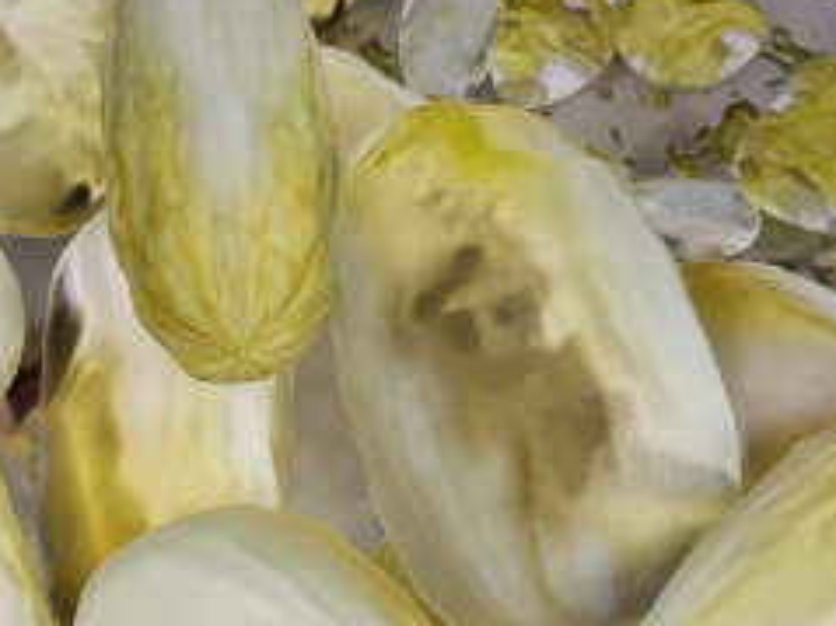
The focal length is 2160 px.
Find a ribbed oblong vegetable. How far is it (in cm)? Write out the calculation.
Location: (243, 40)
Edges: (104, 155), (339, 155)
Apparent span = 339 - 104 = 235 px
True span ≈ 6.0 cm
Depth = focal length × true span / apparent span = 2160 × 6.0 / 235 = 55.1 cm
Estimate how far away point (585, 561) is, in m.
0.481
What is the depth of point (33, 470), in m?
0.608
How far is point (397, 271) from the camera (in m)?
0.518
